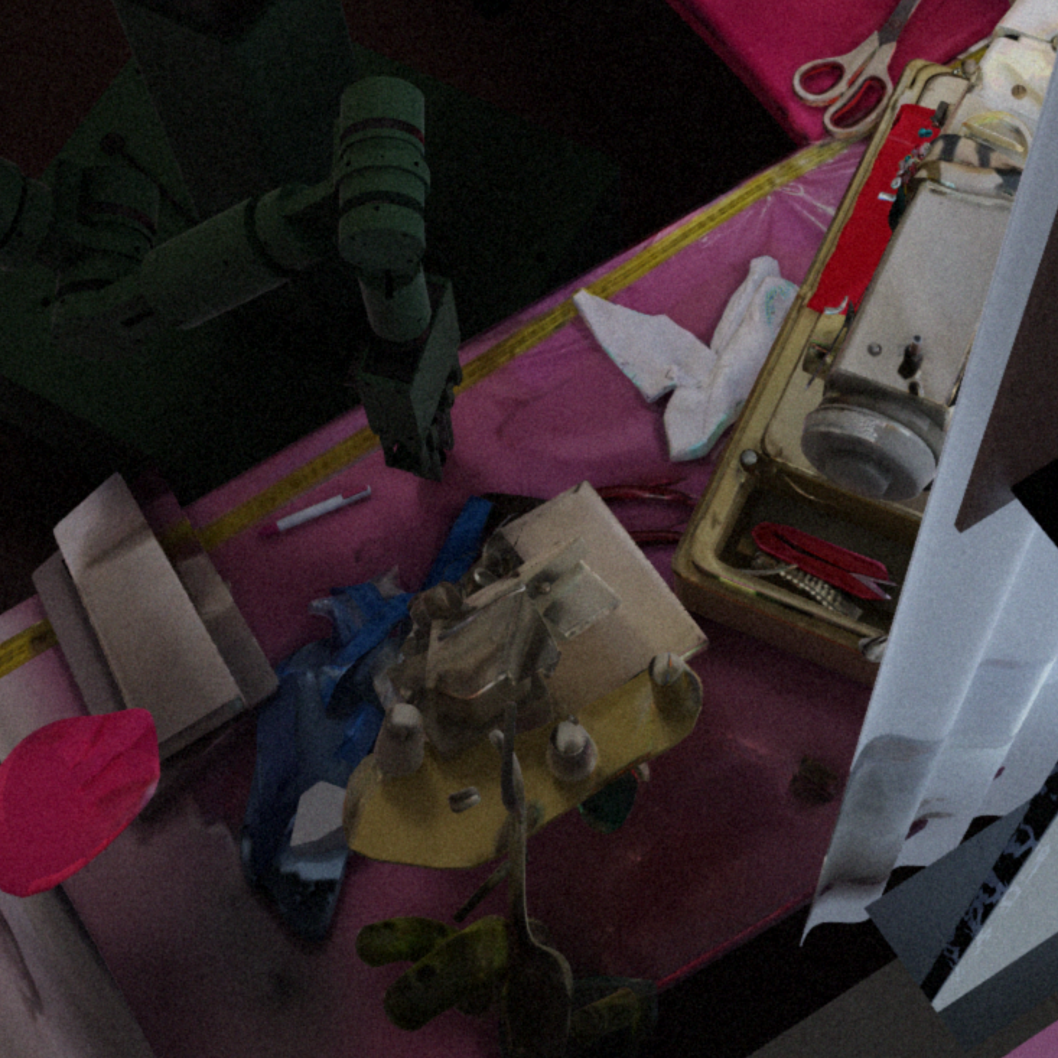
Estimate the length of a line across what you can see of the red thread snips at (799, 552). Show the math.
Physical size ≈ 10.0 cm
Opposite edges: (750, 533), (876, 583)
Size in pixels = √((876 − 750)² + (583 − 533)²) = 136 px
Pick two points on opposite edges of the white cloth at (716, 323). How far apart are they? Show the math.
Physical size ≈ 14.9 cm
Opposite edges: (630, 378), (787, 280)
Size in pixels = √((787 − 630)² + (378 − 280)²) = 185 px
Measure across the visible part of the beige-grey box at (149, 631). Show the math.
Physical size ≈ 22.6 cm
Opposite edges: (83, 500), (214, 761)
Size in pixels = √((214 − 83)² + (761 − 500)²) = 292 px
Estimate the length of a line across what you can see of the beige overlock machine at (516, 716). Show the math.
Physical size ≈ 20.8 cm
Opposite edges: (385, 648), (637, 779)
Size in pixels = √((637 − 385)² + (779 − 648)²) = 284 px
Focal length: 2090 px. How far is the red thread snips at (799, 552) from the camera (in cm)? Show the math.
Depth = focal length × physical size / size in pixels = 2090 × 10.0 / 136 = 153.7 cm
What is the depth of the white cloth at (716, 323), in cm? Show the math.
Depth = focal length × physical size / size in pixels = 2090 × 14.9 / 185 = 168.3 cm
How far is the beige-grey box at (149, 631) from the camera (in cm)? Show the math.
Depth = focal length × physical size / size in pixels = 2090 × 22.6 / 292 = 161.8 cm
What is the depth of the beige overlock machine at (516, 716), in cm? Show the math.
Depth = focal length × physical size / size in pixels = 2090 × 20.8 / 284 = 153.1 cm
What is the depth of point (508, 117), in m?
2.316
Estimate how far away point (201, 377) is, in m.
2.213
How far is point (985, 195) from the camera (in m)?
1.402
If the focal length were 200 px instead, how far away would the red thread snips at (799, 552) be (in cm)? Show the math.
Depth = focal length × physical size / size in pixels = 200 × 10.0 / 136 = 14.7 cm
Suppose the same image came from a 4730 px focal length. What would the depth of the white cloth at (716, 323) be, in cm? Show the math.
Depth = focal length × physical size / size in pixels = 4730 × 14.9 / 185 = 381.0 cm
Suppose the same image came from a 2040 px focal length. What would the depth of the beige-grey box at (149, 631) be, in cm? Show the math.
Depth = focal length × physical size / size in pixels = 2040 × 22.6 / 292 = 157.9 cm
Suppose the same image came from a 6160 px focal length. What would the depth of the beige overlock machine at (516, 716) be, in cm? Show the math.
Depth = focal length × physical size / size in pixels = 6160 × 20.8 / 284 = 451.2 cm
